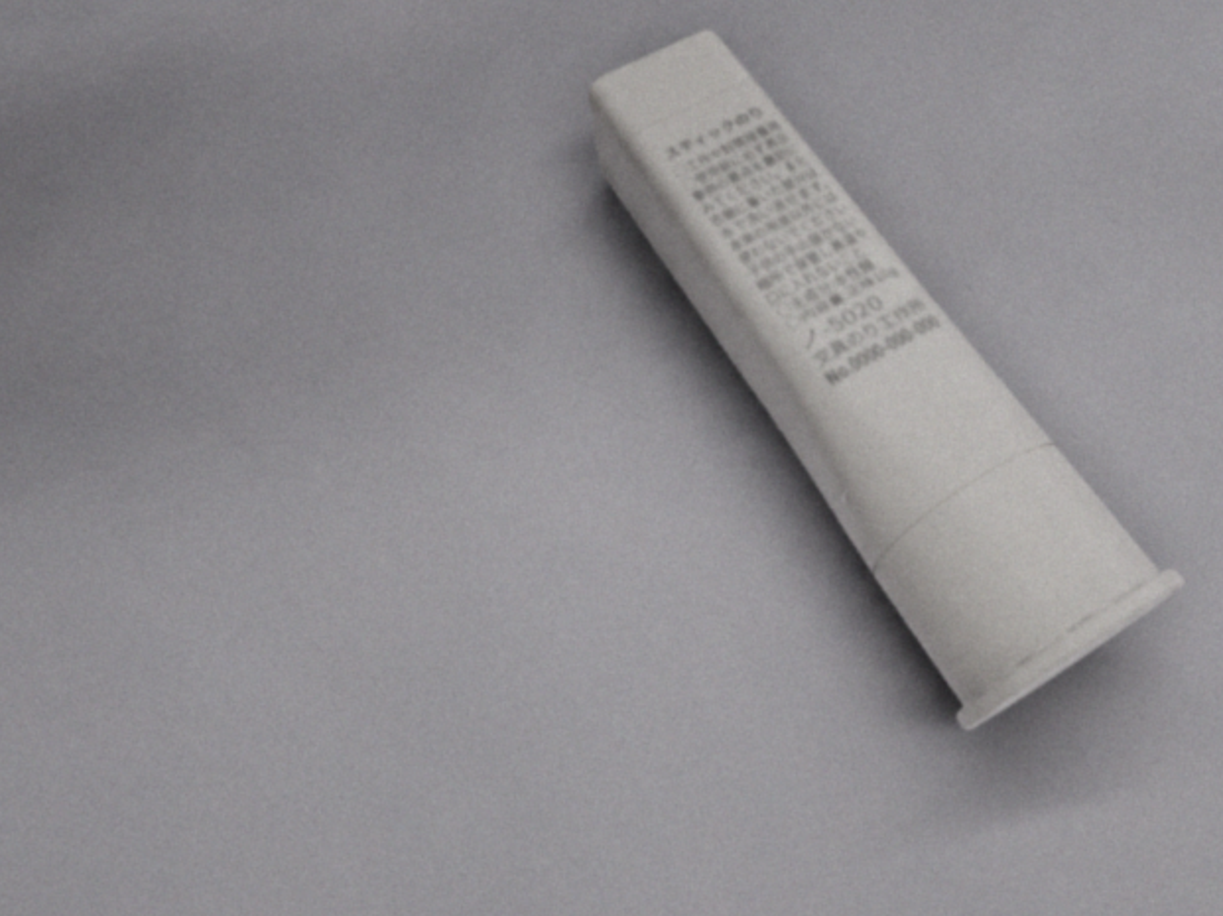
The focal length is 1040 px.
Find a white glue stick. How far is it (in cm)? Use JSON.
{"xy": [832, 310], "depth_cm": 11.5}
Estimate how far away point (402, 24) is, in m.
0.162
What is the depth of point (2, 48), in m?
0.160
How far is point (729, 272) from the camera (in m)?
0.119
